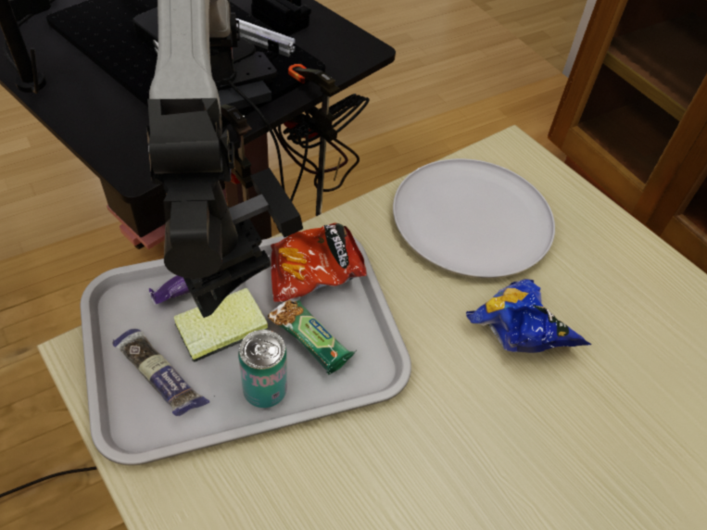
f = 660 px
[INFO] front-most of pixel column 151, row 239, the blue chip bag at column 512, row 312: The blue chip bag at column 512, row 312.
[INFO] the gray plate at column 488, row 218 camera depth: 109.5 centimeters.
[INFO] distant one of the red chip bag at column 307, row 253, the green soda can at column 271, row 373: The red chip bag.
